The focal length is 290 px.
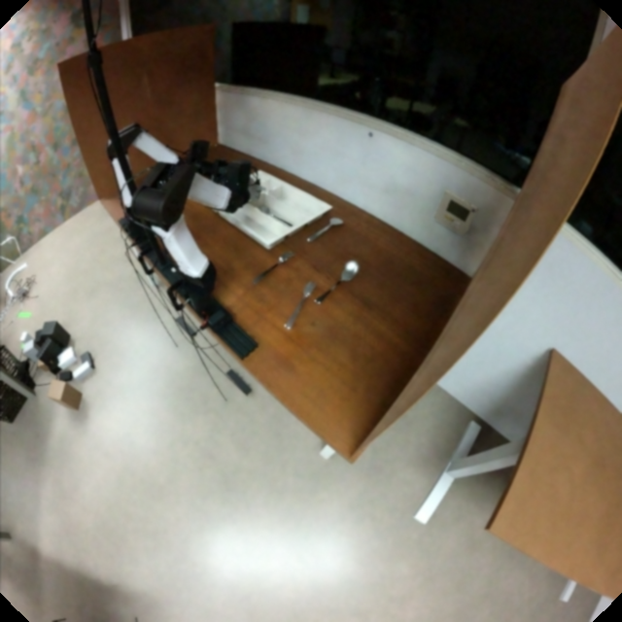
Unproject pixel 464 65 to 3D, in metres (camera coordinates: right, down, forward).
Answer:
(0.461, -0.738, 0.558)

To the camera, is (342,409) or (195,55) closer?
(342,409)

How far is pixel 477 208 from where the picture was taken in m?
0.81

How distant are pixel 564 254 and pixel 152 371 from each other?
1937 mm

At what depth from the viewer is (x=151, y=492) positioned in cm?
106.1

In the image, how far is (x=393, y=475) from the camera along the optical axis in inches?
47.85

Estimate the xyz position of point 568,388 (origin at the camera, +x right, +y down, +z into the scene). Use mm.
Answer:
(933, 280, 729)

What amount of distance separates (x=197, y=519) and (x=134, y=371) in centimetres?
87.9

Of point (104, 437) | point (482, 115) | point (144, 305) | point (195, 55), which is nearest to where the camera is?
point (482, 115)

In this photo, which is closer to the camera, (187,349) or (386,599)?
(386,599)

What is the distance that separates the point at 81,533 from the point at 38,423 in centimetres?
72.8

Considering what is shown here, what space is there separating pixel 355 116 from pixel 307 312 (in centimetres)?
75.7

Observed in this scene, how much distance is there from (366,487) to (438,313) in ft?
2.94

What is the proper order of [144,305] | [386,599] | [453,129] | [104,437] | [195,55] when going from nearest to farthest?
[453,129] < [386,599] < [195,55] < [104,437] < [144,305]

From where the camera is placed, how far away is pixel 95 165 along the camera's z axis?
3.347ft

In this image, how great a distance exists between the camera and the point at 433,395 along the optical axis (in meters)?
1.48

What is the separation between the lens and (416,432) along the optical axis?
4.420 ft

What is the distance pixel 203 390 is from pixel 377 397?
1.04 metres

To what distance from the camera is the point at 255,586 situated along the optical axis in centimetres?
85.7

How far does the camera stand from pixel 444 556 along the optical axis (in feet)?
3.12

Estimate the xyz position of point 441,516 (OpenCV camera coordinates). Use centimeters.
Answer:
(65.1, 102.4, 108.2)

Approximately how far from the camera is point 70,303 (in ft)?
5.36

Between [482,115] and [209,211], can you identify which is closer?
[482,115]
